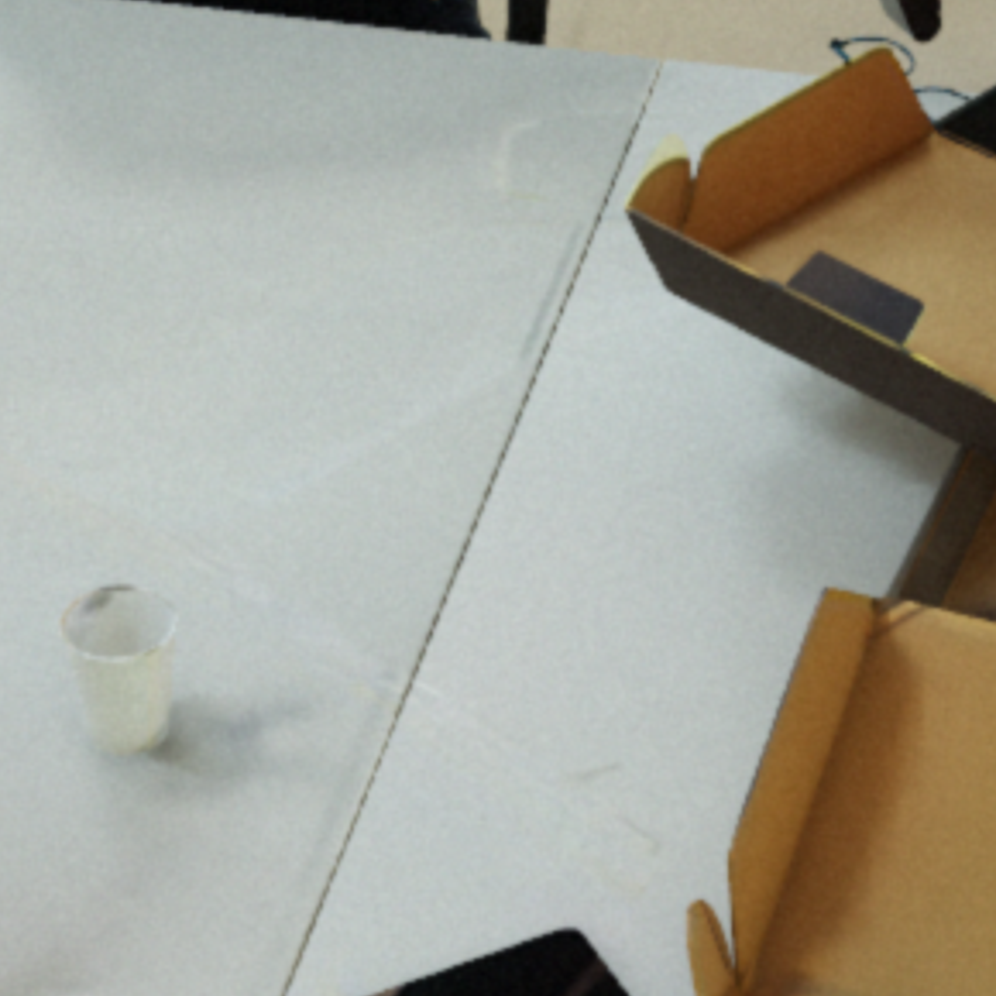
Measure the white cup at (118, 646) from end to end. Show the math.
Real size ~ 8.9 cm
Opposite edges: (118, 583), (118, 754)
Size in pixels = 754 - 583 = 171 px
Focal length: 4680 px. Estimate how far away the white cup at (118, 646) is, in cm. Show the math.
Depth = focal length * real size / size in pixels = 4680 * 8.9 / 171 = 243.6 cm
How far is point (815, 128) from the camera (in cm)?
270.0
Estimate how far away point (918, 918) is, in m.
2.311
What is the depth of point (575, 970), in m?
2.297
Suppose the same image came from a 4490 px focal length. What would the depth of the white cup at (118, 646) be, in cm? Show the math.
Depth = focal length * real size / size in pixels = 4490 * 8.9 / 171 = 233.7 cm
